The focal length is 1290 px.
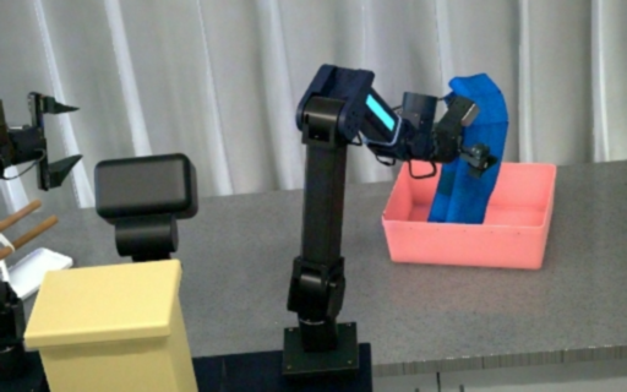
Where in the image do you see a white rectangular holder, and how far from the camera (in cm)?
(37,262), 266.4 cm

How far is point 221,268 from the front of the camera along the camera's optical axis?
2.57 meters

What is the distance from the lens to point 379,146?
215.6 cm

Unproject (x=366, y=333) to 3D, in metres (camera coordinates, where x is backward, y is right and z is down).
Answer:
(-2.331, 0.097, 0.250)

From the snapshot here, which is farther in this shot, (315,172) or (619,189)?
(619,189)

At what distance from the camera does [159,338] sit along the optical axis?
1.66 meters

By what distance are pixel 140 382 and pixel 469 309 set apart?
83.9 cm

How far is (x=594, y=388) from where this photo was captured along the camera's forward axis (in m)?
2.31

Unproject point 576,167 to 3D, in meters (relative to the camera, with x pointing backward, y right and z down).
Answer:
(-2.745, 0.561, -0.061)

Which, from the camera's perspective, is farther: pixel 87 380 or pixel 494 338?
pixel 494 338

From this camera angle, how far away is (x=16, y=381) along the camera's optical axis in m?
2.08

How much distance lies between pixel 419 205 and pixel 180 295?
54.1cm

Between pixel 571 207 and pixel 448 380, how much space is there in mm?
515

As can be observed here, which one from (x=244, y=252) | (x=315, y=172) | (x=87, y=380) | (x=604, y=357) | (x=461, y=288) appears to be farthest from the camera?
(x=244, y=252)

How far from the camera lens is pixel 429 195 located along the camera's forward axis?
2.67 meters

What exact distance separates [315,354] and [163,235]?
0.31 meters

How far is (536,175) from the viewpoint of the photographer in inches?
101.85

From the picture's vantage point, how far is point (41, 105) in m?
2.20
